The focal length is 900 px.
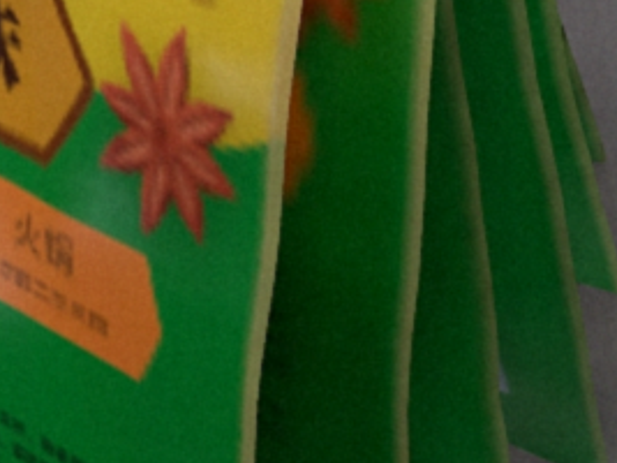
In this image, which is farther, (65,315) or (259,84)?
(65,315)

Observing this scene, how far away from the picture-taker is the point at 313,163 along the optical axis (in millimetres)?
88

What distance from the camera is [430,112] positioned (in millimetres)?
94

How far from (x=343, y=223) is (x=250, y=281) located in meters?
0.015

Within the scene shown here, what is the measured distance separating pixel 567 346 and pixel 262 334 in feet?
0.209

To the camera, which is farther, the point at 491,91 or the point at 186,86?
the point at 491,91

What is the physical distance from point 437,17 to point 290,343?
3.8 cm

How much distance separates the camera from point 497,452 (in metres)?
0.117

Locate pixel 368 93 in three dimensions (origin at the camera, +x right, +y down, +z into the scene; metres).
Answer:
(0.005, -0.012, 0.081)

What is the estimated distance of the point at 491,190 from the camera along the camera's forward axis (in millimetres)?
115

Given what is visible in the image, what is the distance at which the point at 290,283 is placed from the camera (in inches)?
3.77

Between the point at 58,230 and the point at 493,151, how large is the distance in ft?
0.169

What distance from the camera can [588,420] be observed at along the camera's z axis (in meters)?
0.138

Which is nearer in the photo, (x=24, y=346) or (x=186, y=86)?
(x=186, y=86)

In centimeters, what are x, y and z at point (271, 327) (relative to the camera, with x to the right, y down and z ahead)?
(-0.4, 1.1, 10.0)

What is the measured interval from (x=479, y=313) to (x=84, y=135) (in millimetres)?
49

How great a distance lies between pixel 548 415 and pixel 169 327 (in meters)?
0.076

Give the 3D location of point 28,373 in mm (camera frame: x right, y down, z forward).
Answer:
(-33, 17, 103)

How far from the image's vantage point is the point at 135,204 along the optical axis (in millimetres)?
86

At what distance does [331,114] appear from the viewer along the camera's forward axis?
0.084 metres

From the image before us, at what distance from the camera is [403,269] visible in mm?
87
